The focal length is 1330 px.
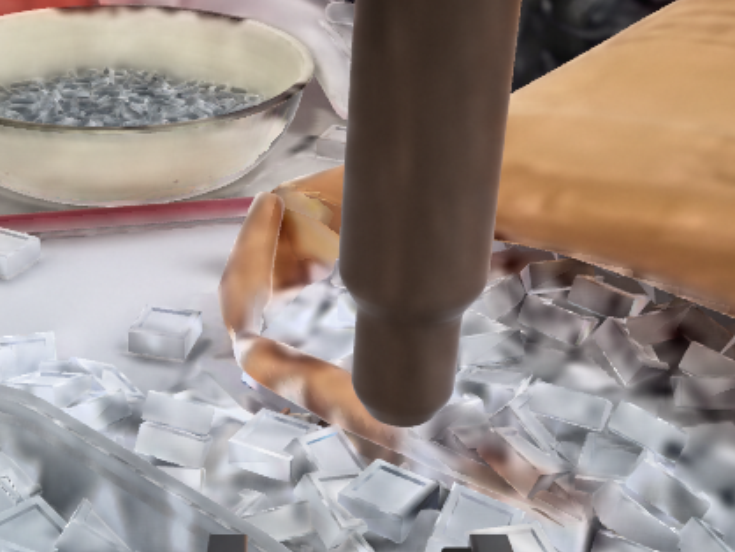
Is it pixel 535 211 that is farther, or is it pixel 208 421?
pixel 535 211

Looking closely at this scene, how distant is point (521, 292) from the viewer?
0.426m

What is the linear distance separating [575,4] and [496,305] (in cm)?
29.8

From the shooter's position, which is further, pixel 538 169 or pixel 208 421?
pixel 538 169

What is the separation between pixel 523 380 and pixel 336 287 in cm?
7.9

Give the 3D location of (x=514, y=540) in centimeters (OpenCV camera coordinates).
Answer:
(3.8, 6.8, 34.6)

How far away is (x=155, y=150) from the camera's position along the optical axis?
20.63 inches

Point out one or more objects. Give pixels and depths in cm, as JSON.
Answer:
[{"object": "red stick", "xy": [51, 224], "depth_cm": 52.3}]

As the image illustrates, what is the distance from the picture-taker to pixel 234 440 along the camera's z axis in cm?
37.7

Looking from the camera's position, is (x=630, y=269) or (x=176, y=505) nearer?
(x=176, y=505)

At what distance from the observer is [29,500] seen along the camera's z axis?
32.2 centimetres

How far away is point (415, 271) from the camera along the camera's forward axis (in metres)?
0.117

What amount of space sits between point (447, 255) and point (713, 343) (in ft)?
0.948

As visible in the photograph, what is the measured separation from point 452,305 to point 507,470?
0.819 feet

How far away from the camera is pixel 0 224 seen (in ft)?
1.697

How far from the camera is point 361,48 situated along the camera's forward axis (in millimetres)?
113

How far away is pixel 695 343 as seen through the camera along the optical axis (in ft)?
1.252

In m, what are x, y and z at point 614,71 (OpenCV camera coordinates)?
(0.093, -0.077, 0.514)
